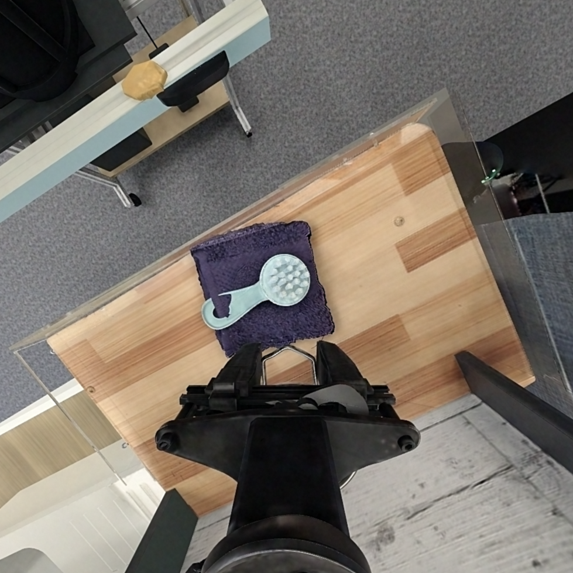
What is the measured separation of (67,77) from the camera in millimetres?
163

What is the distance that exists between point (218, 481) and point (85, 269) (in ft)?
3.00

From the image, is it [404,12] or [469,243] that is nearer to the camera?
[469,243]

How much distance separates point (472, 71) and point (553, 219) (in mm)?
910

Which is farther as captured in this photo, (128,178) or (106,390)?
(128,178)

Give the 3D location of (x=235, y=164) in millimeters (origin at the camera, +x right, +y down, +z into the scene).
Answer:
(-170, -408, 742)

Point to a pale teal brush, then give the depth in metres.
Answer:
(287,285), 0.165 metres

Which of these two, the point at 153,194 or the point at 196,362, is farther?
the point at 153,194

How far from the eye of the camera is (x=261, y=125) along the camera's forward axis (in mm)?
719

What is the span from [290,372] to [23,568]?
537mm

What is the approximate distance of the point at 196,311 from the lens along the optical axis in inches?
8.16

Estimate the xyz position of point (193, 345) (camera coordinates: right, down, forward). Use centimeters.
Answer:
(-9.0, 5.7, 21.3)

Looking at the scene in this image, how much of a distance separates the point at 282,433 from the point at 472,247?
0.22 meters

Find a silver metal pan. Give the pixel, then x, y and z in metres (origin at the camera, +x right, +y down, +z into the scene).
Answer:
[270,356], at (-0.010, 0.045, 0.141)

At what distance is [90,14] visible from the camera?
158 mm

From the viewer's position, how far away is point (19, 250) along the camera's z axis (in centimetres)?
80.5

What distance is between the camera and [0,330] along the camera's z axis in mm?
860

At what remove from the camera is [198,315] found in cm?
20.8

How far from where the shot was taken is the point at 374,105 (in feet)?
2.31
